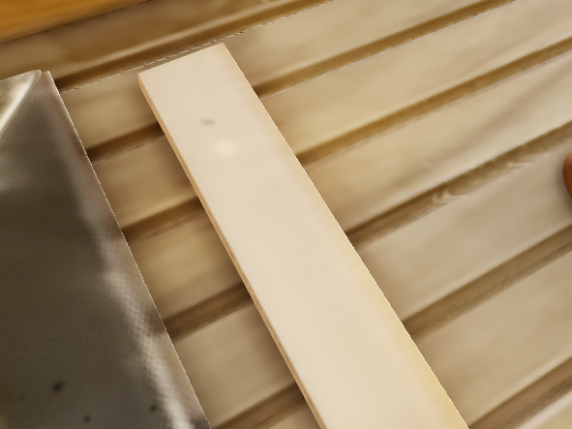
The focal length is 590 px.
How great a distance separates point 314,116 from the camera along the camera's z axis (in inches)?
7.51

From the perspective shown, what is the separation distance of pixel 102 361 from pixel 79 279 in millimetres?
23

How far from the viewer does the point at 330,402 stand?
0.142 meters

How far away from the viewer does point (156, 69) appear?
0.188 metres

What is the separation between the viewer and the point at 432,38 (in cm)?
21.0

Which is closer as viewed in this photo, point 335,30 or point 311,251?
point 311,251

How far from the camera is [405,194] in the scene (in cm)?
17.8

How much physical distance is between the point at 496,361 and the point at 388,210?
0.168ft

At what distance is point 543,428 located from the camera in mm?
148

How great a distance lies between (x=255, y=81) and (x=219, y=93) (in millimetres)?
18

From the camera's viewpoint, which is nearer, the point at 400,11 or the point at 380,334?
the point at 380,334

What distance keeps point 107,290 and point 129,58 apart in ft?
0.278

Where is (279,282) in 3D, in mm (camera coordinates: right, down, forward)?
(-2, 18, 156)

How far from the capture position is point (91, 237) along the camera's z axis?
162 millimetres

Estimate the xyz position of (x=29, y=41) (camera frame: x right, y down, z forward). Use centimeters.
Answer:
(-8.6, -5.8, 20.0)

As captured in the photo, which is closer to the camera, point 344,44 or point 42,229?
point 42,229

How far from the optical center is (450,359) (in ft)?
0.509

